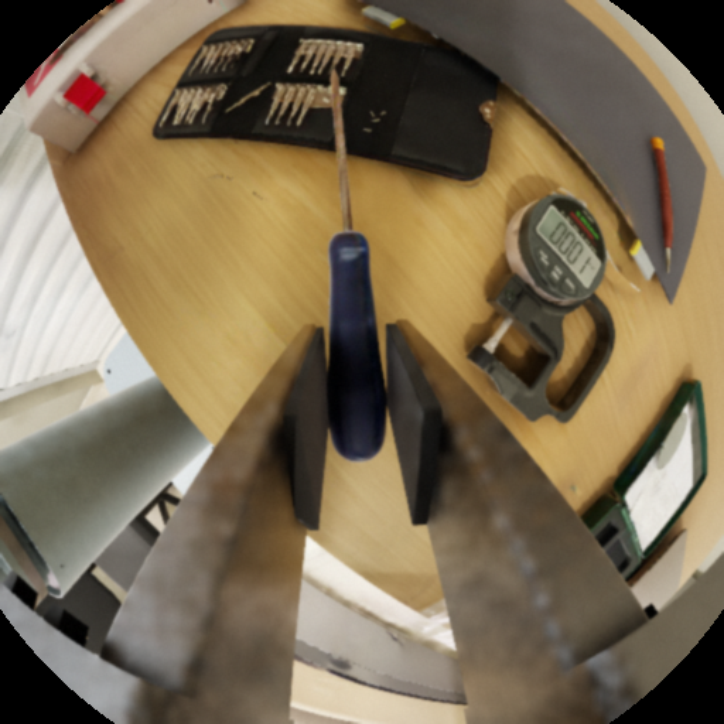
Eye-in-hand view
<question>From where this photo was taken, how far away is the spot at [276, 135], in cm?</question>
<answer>12 centimetres.</answer>
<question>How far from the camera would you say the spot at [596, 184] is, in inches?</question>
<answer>5 inches.</answer>
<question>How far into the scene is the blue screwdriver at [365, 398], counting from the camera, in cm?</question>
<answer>8 centimetres.</answer>
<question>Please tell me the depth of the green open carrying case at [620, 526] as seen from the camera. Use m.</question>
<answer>0.16 metres.</answer>
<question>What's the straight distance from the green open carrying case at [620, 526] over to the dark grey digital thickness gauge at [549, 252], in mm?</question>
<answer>239 millimetres.</answer>
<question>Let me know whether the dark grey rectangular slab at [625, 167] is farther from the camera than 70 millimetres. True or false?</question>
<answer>True.</answer>
